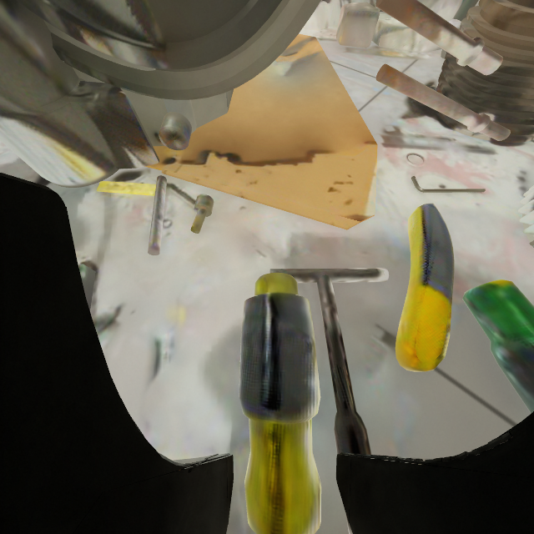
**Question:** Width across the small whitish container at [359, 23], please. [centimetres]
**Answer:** 5.3 cm

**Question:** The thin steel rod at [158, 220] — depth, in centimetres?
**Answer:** 16.6 cm

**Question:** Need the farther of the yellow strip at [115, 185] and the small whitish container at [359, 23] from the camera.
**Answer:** the small whitish container

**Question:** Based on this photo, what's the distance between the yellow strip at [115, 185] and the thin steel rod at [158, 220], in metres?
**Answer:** 0.065 m

